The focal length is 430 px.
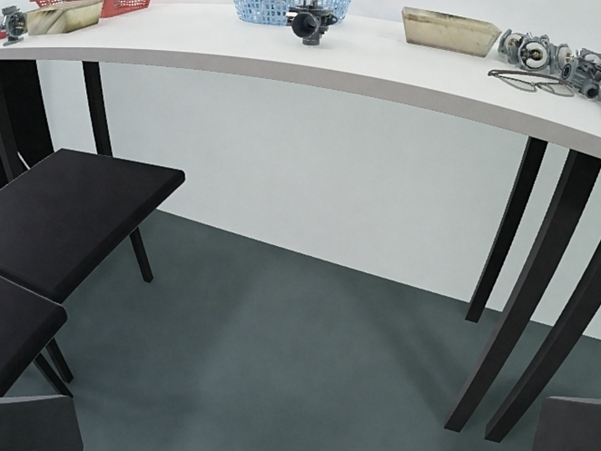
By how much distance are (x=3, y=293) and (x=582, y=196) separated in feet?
2.945

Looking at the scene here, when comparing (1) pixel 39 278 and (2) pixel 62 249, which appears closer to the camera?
(1) pixel 39 278

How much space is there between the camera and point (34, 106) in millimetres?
1435

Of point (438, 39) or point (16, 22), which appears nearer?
point (438, 39)

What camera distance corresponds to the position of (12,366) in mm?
496

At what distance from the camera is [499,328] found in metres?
0.676

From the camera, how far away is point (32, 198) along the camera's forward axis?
835mm

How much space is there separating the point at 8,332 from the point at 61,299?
0.111 m

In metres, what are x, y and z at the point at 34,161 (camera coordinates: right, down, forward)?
(-1.075, -0.262, 1.514)

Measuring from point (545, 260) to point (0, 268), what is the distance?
2.994 ft

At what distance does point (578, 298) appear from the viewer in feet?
1.912

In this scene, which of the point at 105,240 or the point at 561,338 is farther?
the point at 105,240

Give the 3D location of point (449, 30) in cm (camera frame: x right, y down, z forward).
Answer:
(23.9, -31.6, 62.1)

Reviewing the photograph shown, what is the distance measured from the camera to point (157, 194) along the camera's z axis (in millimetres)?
865

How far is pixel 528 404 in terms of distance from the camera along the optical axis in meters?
0.734

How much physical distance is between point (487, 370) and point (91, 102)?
1.365 metres

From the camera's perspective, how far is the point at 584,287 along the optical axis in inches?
22.52
